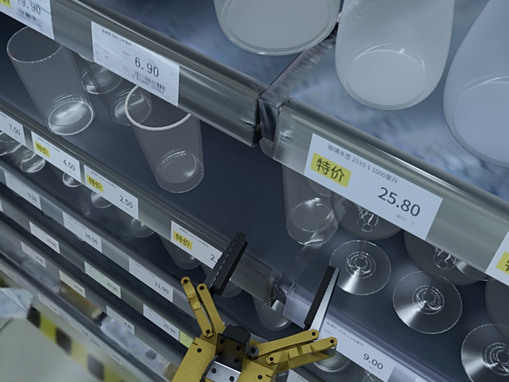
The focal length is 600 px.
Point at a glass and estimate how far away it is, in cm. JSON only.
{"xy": [40, 60], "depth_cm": 69.8}
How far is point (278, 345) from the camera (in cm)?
56.3
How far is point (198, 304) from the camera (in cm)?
59.2
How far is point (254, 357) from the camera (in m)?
0.56
